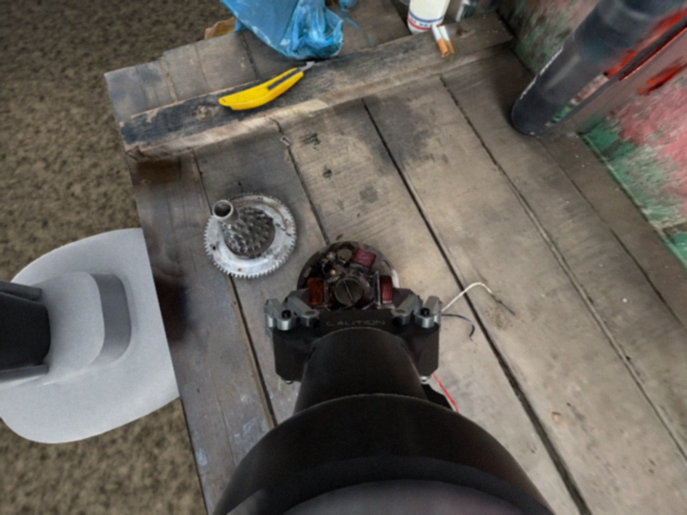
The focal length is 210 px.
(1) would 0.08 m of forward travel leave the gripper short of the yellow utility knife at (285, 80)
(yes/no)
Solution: yes
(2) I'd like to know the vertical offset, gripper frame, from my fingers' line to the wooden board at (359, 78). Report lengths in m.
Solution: up: 0.302 m
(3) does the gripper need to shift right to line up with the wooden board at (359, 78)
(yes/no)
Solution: yes
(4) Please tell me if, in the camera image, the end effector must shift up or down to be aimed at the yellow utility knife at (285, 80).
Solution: up
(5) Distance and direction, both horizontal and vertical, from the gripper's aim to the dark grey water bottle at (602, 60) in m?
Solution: right: 0.272 m / up: 0.245 m
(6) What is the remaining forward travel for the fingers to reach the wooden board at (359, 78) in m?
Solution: about 0.146 m
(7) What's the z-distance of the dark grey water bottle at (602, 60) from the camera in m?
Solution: about 0.227 m
